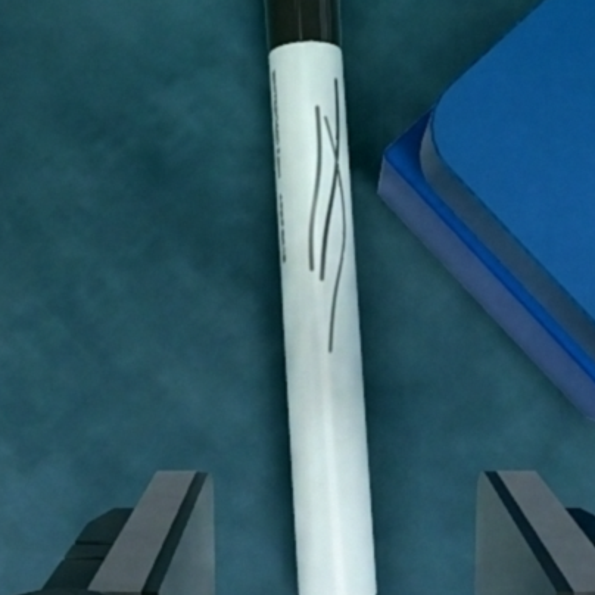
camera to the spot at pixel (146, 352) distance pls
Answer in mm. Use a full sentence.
The spot at pixel (146, 352) lies at roughly 195 mm from the camera.

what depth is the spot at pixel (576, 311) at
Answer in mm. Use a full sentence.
From where the picture was taken, the spot at pixel (576, 311) is about 134 mm away.

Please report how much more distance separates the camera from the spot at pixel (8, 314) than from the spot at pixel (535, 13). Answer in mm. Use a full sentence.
The front-to-back separation from the spot at pixel (535, 13) back to the spot at pixel (8, 314) is 65 mm.

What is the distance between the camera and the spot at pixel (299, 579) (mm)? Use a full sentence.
The range from the camera to the spot at pixel (299, 579) is 180 mm.

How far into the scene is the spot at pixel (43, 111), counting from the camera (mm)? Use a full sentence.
The distance between the lens and the spot at pixel (43, 111) is 200 mm.

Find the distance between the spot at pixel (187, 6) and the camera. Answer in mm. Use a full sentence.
The depth of the spot at pixel (187, 6) is 199 mm.

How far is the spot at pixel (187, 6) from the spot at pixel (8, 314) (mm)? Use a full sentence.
Measured point to point, the spot at pixel (187, 6) and the spot at pixel (8, 314) are 77 mm apart.

